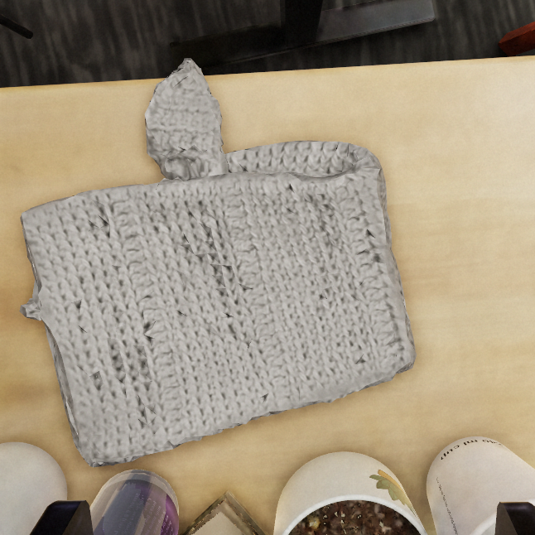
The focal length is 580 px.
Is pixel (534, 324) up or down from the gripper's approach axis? For pointing at pixel (534, 324), the required vertical shift in gripper coordinates is down.
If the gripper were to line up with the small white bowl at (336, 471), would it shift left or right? Right, no doubt.
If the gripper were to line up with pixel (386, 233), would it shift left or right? Right, no doubt.
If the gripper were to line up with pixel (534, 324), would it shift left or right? Right, no doubt.
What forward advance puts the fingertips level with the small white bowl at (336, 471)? That'd be 15.2 cm.
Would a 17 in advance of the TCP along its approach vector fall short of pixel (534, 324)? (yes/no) no
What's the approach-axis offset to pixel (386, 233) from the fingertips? Estimated 19.9 cm.
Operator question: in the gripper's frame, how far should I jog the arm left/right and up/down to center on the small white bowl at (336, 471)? The gripper should go 1.4 cm right and 10.7 cm down.
